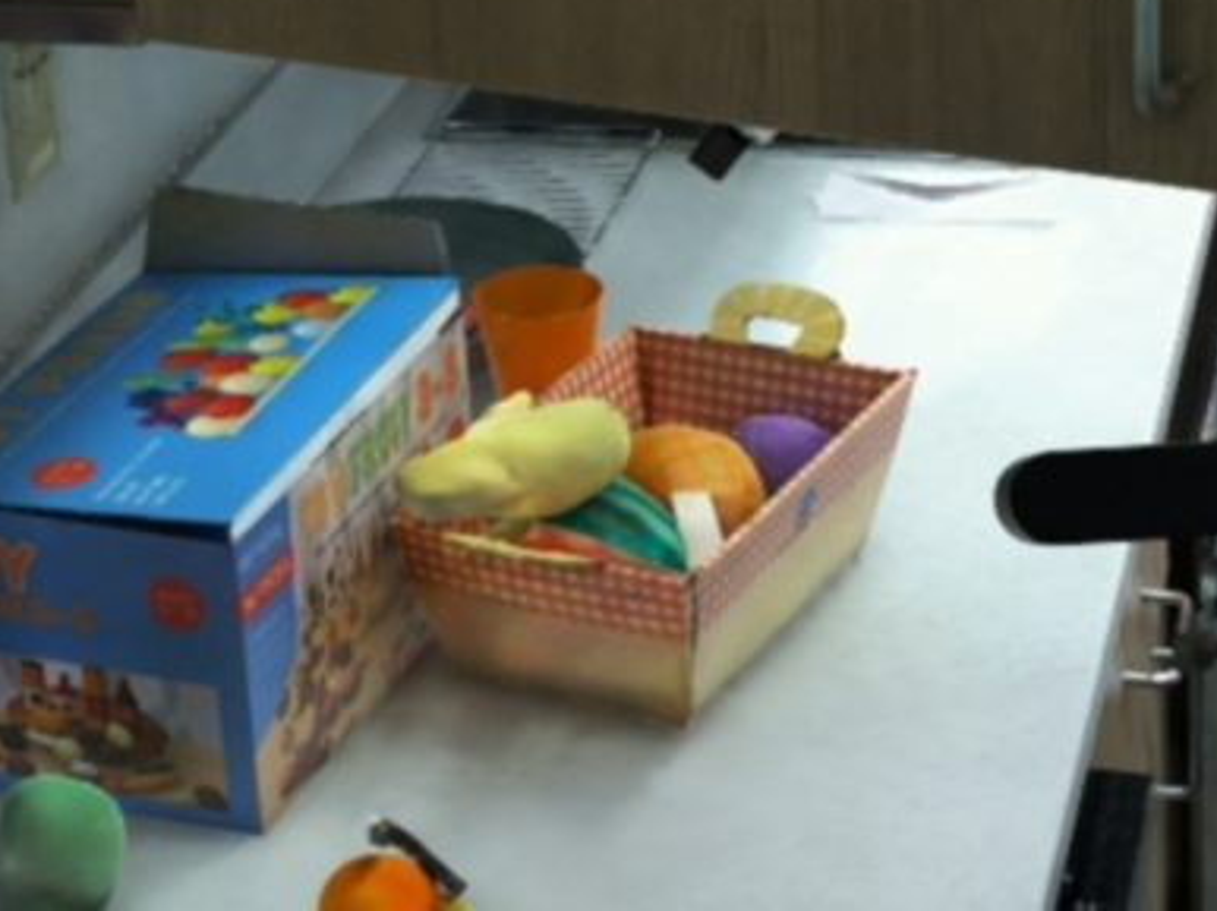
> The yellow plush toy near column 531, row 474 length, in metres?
around 0.11m
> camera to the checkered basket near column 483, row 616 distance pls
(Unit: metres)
around 1.92m
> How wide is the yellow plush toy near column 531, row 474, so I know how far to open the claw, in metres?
around 0.06m
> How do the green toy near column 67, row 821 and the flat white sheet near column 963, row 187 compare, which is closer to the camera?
the green toy
